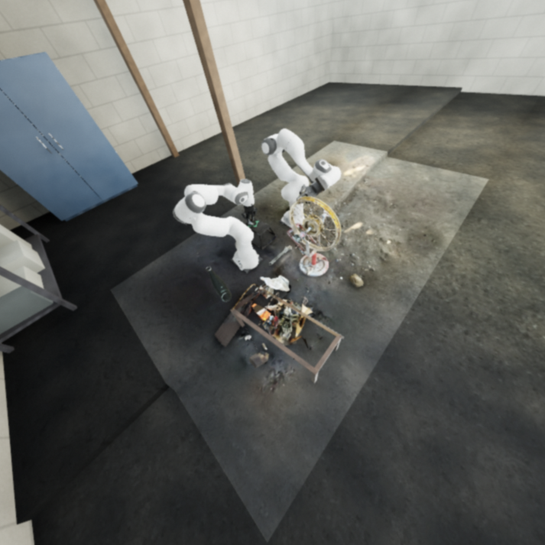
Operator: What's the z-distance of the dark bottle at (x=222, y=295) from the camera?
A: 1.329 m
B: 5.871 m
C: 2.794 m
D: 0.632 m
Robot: A: 1.329 m
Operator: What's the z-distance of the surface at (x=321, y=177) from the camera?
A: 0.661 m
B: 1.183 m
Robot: B: 1.183 m
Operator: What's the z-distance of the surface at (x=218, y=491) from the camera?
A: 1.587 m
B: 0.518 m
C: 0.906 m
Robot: C: 0.906 m
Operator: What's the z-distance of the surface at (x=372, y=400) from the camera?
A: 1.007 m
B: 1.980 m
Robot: A: 1.007 m
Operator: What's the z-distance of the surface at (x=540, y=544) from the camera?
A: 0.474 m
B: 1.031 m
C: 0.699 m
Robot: C: 0.699 m
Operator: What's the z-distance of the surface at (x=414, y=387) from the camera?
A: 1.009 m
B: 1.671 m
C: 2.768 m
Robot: A: 1.009 m
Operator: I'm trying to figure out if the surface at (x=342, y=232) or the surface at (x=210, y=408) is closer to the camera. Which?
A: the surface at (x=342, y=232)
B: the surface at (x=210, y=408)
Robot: B: the surface at (x=210, y=408)
